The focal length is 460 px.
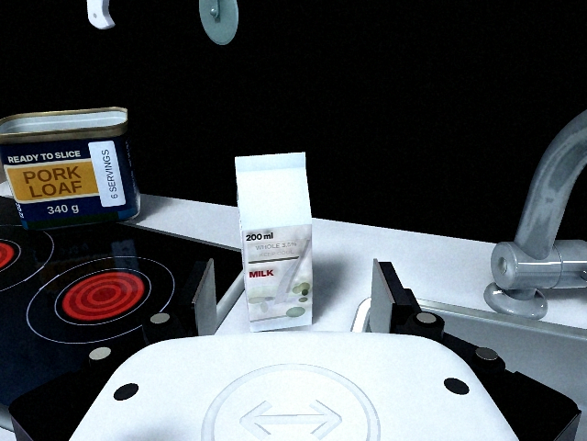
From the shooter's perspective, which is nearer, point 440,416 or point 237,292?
point 440,416

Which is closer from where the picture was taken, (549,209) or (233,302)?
(549,209)

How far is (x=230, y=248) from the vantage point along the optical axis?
35.3cm

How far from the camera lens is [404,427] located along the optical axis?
99 mm

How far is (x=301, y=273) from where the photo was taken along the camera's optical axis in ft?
0.856

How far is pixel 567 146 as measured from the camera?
23.5cm

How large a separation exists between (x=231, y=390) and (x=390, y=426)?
0.037 metres

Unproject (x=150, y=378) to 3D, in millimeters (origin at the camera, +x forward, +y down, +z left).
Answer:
(117, 40, 36)

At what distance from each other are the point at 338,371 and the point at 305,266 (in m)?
0.145

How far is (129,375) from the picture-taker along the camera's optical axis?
0.392ft

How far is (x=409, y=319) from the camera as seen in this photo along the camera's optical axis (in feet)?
0.522

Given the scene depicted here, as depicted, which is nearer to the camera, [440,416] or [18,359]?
[440,416]

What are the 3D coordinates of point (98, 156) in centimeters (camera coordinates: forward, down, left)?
(35.7, -5.0, 15.2)

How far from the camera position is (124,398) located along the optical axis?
111 millimetres

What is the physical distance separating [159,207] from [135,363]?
12.37 inches

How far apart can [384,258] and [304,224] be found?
122mm

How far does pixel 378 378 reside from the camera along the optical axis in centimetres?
11.3
